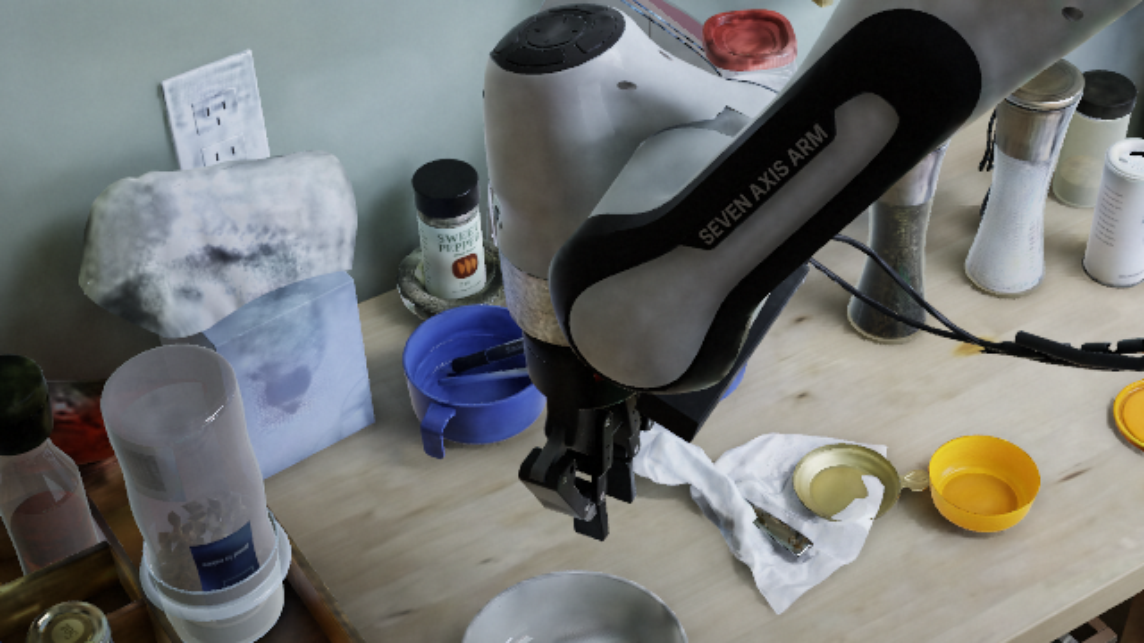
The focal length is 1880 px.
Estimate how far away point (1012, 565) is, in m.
1.266
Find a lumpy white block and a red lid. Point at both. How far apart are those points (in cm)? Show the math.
Lumpy white block: at (136, 250), depth ≈ 124.0 cm
Red lid: at (771, 49), depth ≈ 135.6 cm
Gap in the image plane ≈ 45.6 cm
Depth gap = 135.6 - 124.0 = 11.6 cm
Straight-line distance = √(gap in the image plane² + depth gap²) = √(45.6² + 11.6²) = 47.1 cm
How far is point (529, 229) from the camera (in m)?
0.985
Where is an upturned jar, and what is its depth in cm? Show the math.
Pixel: (197, 531)
Opposite edges: (157, 348), (219, 589)
Apparent span = √((219 - 157)² + (589 - 348)²) = 249 px
Real span ≈ 15.8 cm
Depth = focal length × real span / apparent span = 1880 × 15.8 / 249 = 119.3 cm
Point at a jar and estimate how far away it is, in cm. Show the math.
Pixel: (456, 279)
Opposite edges: (422, 255), (482, 248)
Apparent span = √((482 - 422)² + (255 - 248)²) = 60 px
Real span ≈ 4.6 cm
Depth = focal length × real span / apparent span = 1880 × 4.6 / 60 = 144.1 cm
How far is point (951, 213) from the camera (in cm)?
154.5
